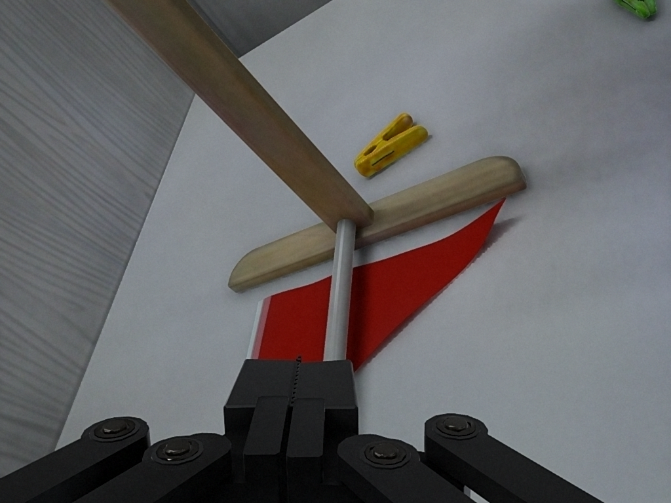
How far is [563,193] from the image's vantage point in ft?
1.097

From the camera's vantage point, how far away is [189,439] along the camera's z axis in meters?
0.069

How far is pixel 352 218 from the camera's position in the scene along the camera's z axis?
15.59 inches

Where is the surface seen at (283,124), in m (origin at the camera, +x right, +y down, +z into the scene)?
(-0.029, -0.070, 0.341)

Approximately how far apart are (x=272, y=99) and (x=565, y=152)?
6.60 inches

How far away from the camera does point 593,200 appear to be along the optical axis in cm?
32.0

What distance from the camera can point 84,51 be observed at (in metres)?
0.658

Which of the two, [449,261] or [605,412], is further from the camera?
[449,261]

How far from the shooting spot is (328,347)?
13.26 inches

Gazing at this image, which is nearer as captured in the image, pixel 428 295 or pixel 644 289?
pixel 644 289

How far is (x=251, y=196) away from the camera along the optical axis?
53.7 cm

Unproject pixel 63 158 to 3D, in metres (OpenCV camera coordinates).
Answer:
(-0.260, -0.089, 0.591)

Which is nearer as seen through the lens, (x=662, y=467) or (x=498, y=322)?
(x=662, y=467)

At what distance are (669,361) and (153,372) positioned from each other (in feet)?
1.158

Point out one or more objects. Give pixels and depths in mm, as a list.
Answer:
- yellow clip [368,160]: 438 mm
- red triangle flag [373,312]: 365 mm
- wooden stand [278,150]: 355 mm

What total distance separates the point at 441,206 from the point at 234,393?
0.992 feet

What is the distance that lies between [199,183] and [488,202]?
0.341 m

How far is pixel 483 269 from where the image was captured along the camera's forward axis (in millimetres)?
336
